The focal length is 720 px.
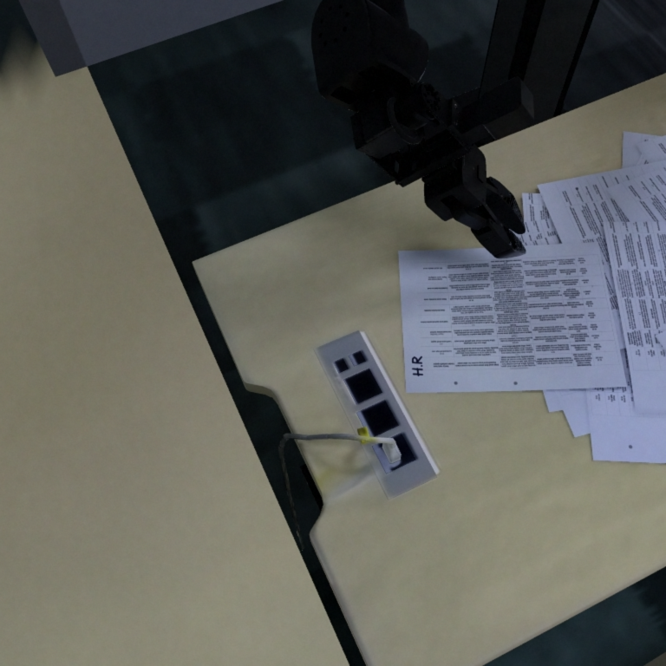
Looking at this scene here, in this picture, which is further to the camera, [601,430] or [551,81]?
[551,81]

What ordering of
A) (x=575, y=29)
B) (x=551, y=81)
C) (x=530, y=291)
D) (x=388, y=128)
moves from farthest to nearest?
(x=551, y=81)
(x=575, y=29)
(x=530, y=291)
(x=388, y=128)

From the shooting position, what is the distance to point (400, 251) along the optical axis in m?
0.975

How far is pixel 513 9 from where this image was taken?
1199mm

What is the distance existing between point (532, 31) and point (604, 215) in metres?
0.409

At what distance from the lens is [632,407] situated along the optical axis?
86.3cm

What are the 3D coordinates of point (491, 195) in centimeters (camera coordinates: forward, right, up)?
(88.6, 19.6, 17.0)

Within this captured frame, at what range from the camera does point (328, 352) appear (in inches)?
35.79

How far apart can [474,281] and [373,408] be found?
226mm

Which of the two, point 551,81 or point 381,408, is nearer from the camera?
point 381,408

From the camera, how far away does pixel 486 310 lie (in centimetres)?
92.9

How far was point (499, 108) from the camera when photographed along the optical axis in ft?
2.383

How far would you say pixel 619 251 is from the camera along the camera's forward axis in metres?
0.952

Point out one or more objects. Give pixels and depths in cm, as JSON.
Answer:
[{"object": "printed sheet", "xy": [634, 444], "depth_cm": 84.4}, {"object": "silver power outlet strip", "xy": [381, 405], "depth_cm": 87.4}, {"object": "grey cord", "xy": [286, 482], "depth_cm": 101.8}]

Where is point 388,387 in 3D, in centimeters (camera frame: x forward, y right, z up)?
(88.6, 6.9, -6.7)

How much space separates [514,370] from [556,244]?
0.201 m

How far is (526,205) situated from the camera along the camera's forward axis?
999 millimetres

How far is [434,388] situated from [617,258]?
0.307 metres
